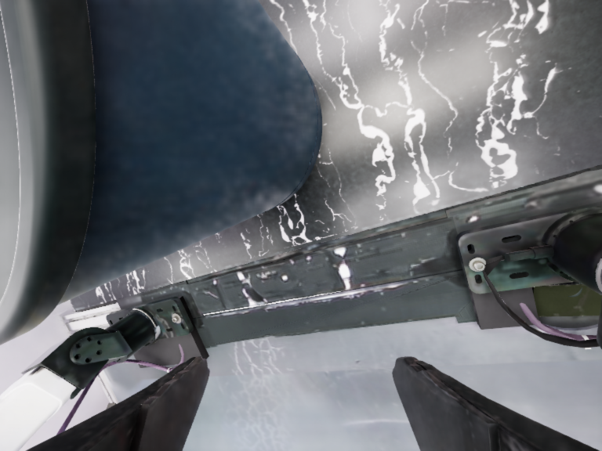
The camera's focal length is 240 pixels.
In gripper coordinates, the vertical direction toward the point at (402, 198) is down.
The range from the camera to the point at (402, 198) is 276mm.
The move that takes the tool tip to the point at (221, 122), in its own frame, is 35mm to the left, 87mm up and 51mm forward.
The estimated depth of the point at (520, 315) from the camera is 259mm.
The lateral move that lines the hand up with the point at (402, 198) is 118mm to the right.
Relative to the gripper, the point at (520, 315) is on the right.
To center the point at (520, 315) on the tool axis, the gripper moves 240mm to the right and 116mm down.
